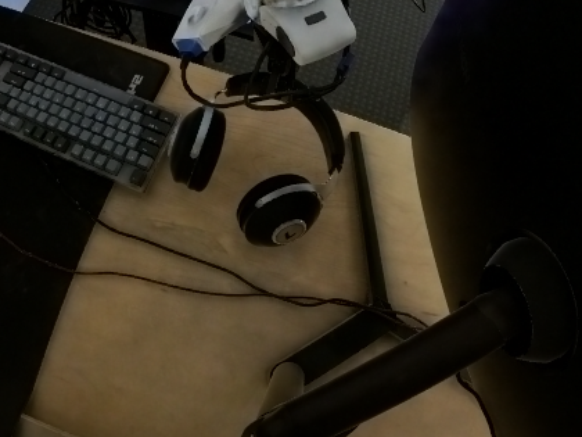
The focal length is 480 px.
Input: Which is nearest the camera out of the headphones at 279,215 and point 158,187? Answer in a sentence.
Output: In the depth comparison of the headphones at 279,215 and point 158,187, the closer one is the headphones at 279,215.
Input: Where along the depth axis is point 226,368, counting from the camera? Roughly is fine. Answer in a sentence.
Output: The depth of point 226,368 is 62 cm.
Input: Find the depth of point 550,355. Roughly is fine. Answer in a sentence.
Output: From the lens, point 550,355 is about 32 cm away.
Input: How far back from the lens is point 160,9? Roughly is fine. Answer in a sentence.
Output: The range from the camera to point 160,9 is 76 cm.
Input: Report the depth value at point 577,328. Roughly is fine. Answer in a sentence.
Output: The distance between the lens and point 577,328 is 30 cm.
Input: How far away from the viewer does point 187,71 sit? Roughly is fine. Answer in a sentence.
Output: From the lens, point 187,71 is about 71 cm away.
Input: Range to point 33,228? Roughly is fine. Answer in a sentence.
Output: The camera is separated from point 33,228 by 61 cm.
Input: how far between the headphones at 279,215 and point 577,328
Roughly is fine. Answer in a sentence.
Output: As the crow flies, the headphones at 279,215 to point 577,328 is 36 cm.
